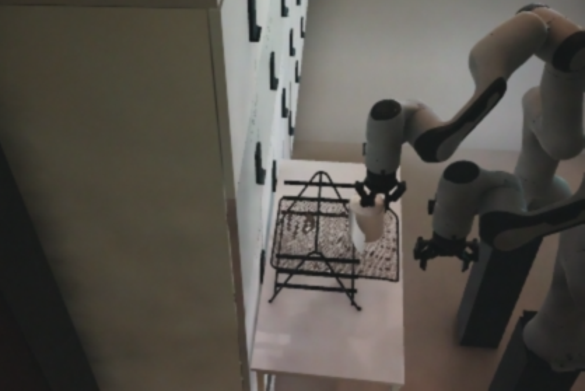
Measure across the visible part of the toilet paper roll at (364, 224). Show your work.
Real size ≈ 9.5 cm
Endpoints: (348, 224), (384, 224)
Size in the image = 384 - 348 = 36 px
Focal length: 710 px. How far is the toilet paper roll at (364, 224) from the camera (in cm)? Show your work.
Distance = focal length * real size / size in the image = 710 * 9.5 / 36 = 187.4 cm
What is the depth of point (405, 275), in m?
2.973
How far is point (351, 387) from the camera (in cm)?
264.1
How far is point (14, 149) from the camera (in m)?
1.400
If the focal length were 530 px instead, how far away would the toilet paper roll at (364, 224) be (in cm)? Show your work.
Distance = focal length * real size / size in the image = 530 * 9.5 / 36 = 139.9 cm
